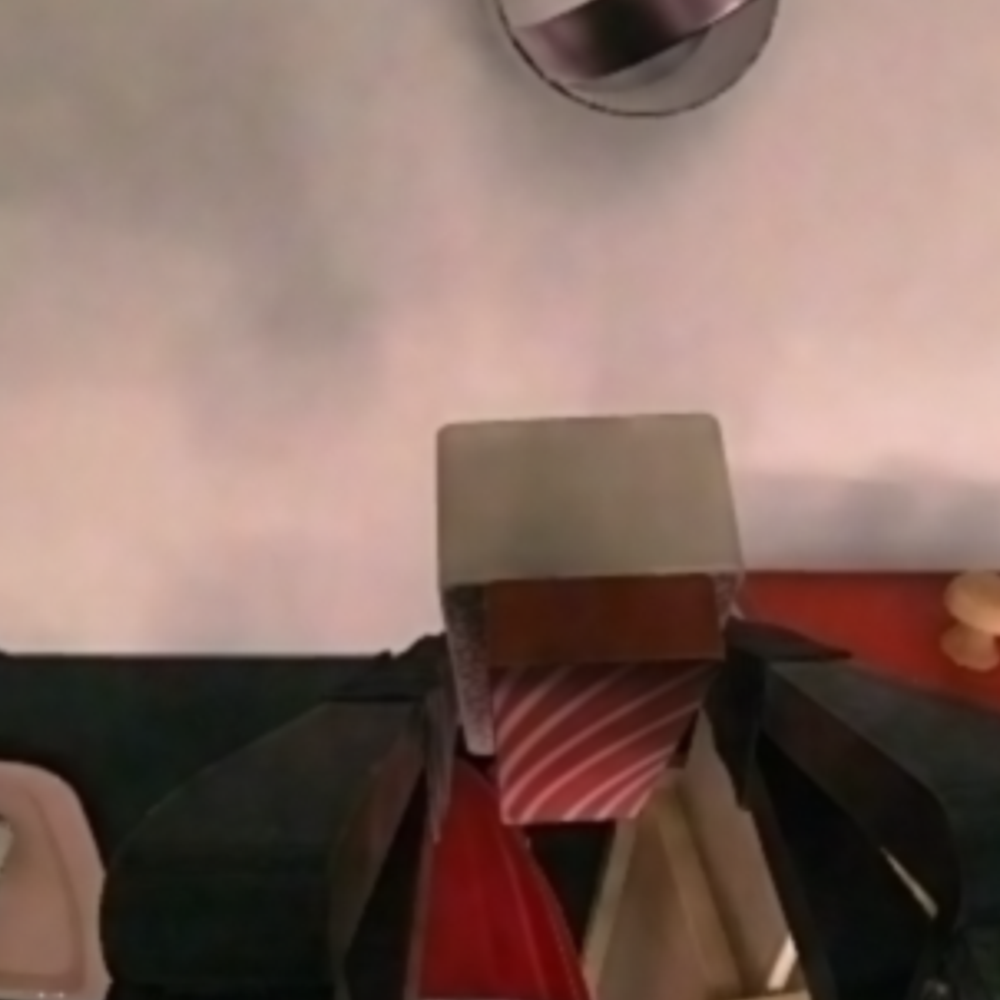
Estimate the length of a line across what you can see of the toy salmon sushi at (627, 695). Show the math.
True span ~ 2.4 cm
Edges: (490, 702), (704, 692)
Span in the image = sqrt((704 - 490)**2 + (702 - 692)**2) = 214 px
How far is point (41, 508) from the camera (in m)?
0.242
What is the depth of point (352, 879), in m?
0.082
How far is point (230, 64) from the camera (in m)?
0.187
